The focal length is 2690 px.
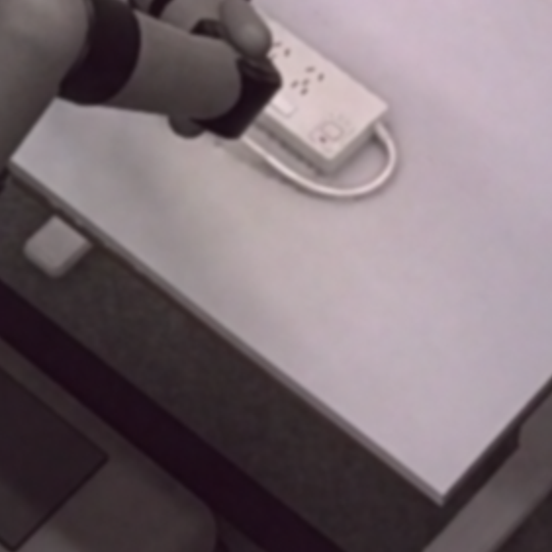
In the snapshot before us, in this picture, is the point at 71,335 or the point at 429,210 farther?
the point at 71,335

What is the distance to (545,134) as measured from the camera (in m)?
2.586

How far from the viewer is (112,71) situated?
201.1cm

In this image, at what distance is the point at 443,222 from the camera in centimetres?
253.5

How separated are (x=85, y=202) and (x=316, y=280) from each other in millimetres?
234

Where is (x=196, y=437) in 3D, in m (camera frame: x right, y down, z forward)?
(-0.092, 0.186, 3.110)

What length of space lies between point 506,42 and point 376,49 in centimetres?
12.7

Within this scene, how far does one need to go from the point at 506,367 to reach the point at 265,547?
66.3cm

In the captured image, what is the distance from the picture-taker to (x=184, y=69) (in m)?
2.092

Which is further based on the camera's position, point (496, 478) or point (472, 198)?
point (496, 478)

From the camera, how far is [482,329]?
247.7cm

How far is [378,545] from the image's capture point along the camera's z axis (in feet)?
9.986

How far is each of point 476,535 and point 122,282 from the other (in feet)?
1.758

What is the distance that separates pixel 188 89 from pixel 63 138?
49.4 centimetres

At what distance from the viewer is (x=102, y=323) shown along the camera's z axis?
3186 mm

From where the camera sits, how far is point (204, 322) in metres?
2.503

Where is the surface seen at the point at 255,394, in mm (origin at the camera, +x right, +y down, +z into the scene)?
(-24, 138, 3140)

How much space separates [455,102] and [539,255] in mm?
186

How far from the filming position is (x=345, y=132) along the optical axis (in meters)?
2.550

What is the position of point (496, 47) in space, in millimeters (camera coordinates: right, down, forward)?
(216, -223, 2637)
